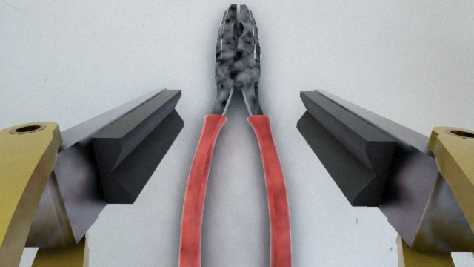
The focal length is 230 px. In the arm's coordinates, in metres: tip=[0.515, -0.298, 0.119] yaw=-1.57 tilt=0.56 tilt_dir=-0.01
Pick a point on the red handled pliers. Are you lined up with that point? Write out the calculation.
Red handled pliers: at (232, 69)
Where the gripper would land: (239, 118)
Error right in the picture: about -0.005 m
Error up in the picture: about 0.027 m
Picture right, in the arm's axes = (cos(yaw), sin(yaw)) = (cos(-1.57), sin(-1.57)) = (0.001, -1.000)
Picture up, in the arm's axes = (-sin(yaw), cos(yaw)) = (1.000, 0.001)
Move = error right * picture right + error up * picture up = -0.005 * (0.001, -1.000) + 0.027 * (1.000, 0.001) = (0.027, 0.005) m
New position = tip + move = (0.515, -0.298) + (0.027, 0.005) = (0.542, -0.293) m
Length of the move = sqrt(0.027^2 + 0.005^2) = 0.027 m
Lined up (within 0.02 m)? 0.027 >= 0.02, so no
